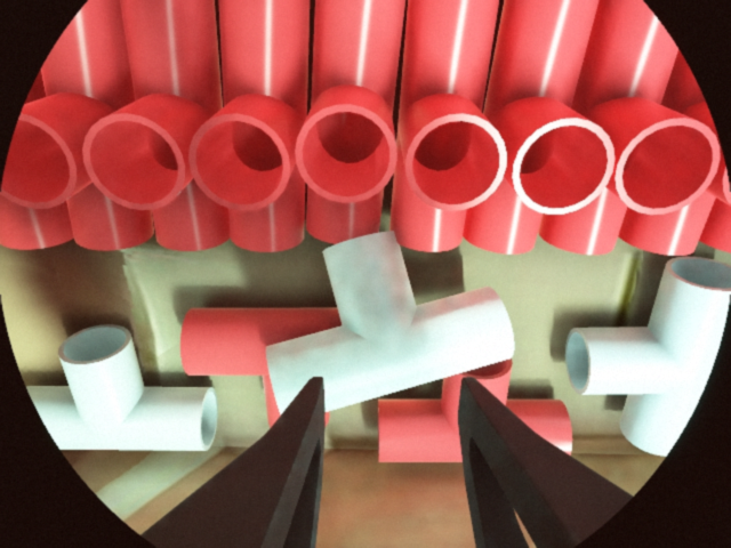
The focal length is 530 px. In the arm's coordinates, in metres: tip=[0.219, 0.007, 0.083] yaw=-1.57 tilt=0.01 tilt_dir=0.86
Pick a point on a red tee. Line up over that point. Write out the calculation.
Red tee: pixel (346, 207)
Going straight down, the gripper lands at: (389, 344)
Error right in the image ≈ -0.013 m
Error up in the image ≈ 0.035 m
Image right, in the arm's axes = (cos(yaw), sin(yaw)) = (cos(-1.57), sin(-1.57)) = (0.001, -1.000)
Image up, in the arm's axes = (-sin(yaw), cos(yaw)) = (1.000, 0.001)
Move = error right * image right + error up * image up = -0.013 * (0.001, -1.000) + 0.035 * (1.000, 0.001) = (0.035, 0.013) m
Target = tip + move = (0.219, 0.007) + (0.035, 0.013) = (0.254, 0.020) m
Distance to move = sqrt(0.035^2 + 0.013^2) = 0.037 m
Already lined up (within 0.02 m)? 0.037 >= 0.02, so no
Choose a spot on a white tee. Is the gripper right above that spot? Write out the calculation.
White tee: pixel (426, 335)
Going straight down, the gripper lands at: (389, 344)
Error right in the image ≈ 0.011 m
Error up in the image ≈ 0.001 m
Image right, in the arm's axes = (cos(yaw), sin(yaw)) = (cos(-1.57), sin(-1.57)) = (0.001, -1.000)
Image up, in the arm's axes = (-sin(yaw), cos(yaw)) = (1.000, 0.001)
Move = error right * image right + error up * image up = 0.011 * (0.001, -1.000) + 0.001 * (1.000, 0.001) = (0.001, -0.011) m
Target = tip + move = (0.219, 0.007) + (0.001, -0.011) = (0.220, -0.004) m
Distance to move = sqrt(0.001^2 + (-0.011)^2) = 0.011 m
Lined up (within 0.02 m)? 0.011 < 0.02, so yes
